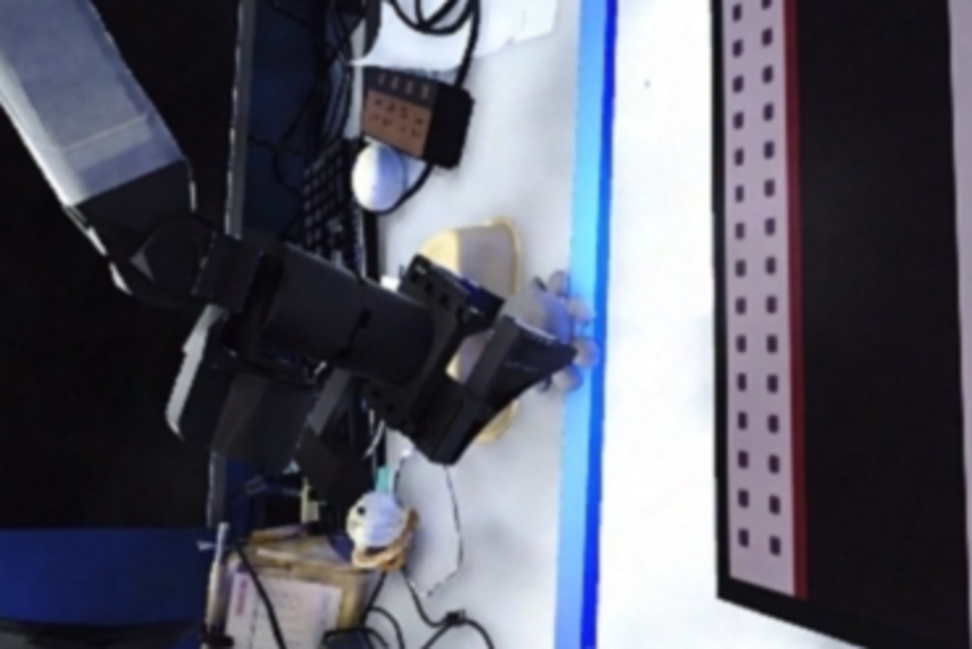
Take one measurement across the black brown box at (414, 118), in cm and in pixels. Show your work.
True span ~ 7.0 cm
Edge pixels: (406, 154), (425, 76)
Span in the image = sqrt((425 - 406)**2 + (154 - 76)**2) = 80 px
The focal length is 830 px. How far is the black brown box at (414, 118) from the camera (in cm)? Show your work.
Depth = focal length * true span / span in the image = 830 * 7.0 / 80 = 72.6 cm
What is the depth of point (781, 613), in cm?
34.1
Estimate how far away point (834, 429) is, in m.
0.33
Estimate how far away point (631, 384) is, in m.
0.54
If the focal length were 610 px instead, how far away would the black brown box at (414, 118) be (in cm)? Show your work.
Depth = focal length * true span / span in the image = 610 * 7.0 / 80 = 53.4 cm
